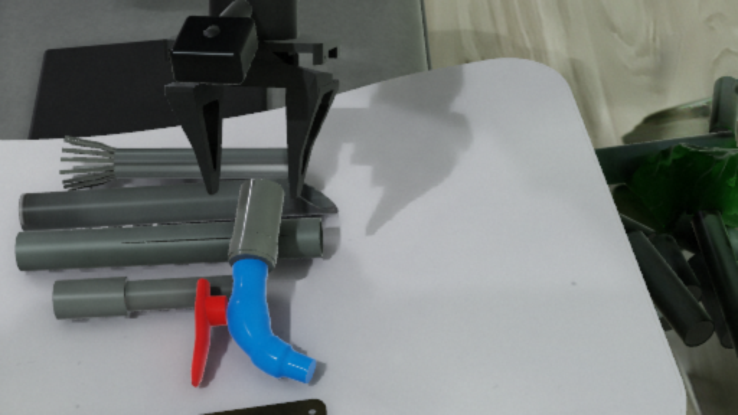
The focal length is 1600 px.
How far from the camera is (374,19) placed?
1.42 meters

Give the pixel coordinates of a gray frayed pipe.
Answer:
(147, 157)

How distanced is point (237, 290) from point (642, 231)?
52.7 cm

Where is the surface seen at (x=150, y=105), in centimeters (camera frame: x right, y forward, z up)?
(-18.3, 134.3, 8.5)

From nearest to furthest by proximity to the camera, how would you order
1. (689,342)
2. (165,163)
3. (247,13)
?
(247,13), (165,163), (689,342)

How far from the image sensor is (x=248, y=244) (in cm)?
104.4

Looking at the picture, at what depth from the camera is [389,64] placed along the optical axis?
137.4 centimetres

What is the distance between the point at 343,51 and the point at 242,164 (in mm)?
268

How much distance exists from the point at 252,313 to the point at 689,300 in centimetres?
47.0

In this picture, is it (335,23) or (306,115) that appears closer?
(306,115)

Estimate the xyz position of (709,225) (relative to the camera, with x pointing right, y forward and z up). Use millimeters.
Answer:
(296, 1390, -16)

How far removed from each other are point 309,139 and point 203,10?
1.515ft

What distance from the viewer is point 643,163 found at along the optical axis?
1514 mm

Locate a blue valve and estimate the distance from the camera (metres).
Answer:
(251, 241), 1.045 metres

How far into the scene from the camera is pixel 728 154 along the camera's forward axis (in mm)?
1437

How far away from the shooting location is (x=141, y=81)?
53.92 inches

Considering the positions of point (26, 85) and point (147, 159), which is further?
point (26, 85)

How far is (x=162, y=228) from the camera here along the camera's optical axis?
1.10 meters

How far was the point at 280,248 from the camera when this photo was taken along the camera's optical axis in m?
1.09
